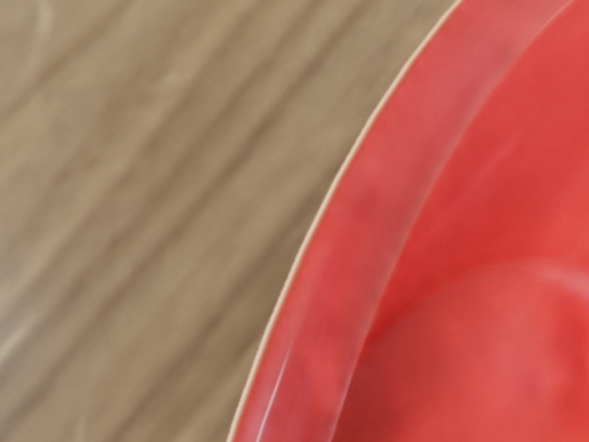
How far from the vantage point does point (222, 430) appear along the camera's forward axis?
5.41 inches

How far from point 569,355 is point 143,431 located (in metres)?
0.066

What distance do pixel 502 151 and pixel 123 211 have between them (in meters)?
0.052

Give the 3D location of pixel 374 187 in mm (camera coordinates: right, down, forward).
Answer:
(5, -2, 58)

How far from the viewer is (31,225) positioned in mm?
120

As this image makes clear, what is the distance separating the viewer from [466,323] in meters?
0.130

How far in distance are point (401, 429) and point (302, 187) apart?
1.61 inches

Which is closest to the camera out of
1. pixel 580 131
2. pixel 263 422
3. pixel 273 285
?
pixel 263 422

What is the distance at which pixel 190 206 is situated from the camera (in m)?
0.132

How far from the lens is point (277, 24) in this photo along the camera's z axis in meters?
0.139

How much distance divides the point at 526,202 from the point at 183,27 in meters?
0.054

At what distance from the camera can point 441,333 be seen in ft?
0.416

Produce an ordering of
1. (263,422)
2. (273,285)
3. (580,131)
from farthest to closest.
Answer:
(273,285) → (580,131) → (263,422)

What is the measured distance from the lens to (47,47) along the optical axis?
4.69 inches

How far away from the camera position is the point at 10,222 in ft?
0.387

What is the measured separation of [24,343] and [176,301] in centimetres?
2.3

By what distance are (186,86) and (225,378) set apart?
0.144 ft

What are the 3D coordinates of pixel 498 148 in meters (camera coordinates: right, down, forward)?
(0.025, -0.009, 0.111)

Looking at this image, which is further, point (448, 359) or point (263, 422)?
point (448, 359)

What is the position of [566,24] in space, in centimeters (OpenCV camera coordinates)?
(2.7, -2.0, 9.2)

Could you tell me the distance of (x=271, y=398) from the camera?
5.2 centimetres

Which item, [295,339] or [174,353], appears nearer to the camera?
[295,339]

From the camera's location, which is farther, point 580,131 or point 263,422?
point 580,131
